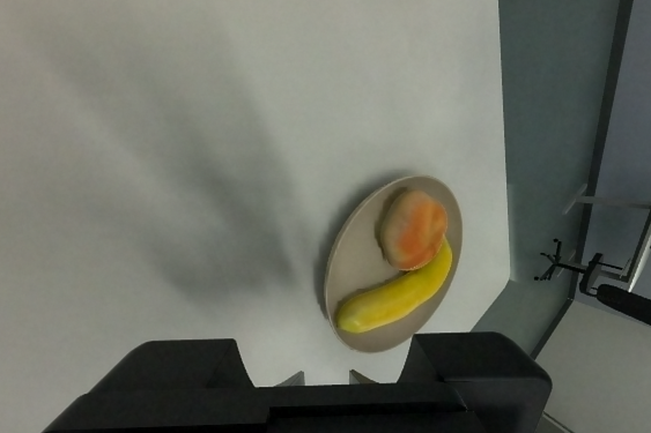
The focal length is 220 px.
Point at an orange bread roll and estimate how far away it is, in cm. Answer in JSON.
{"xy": [414, 222], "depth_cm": 22.8}
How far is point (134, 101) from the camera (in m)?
0.135
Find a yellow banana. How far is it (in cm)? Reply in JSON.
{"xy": [392, 298], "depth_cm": 26.1}
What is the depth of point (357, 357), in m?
0.314
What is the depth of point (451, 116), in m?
0.283
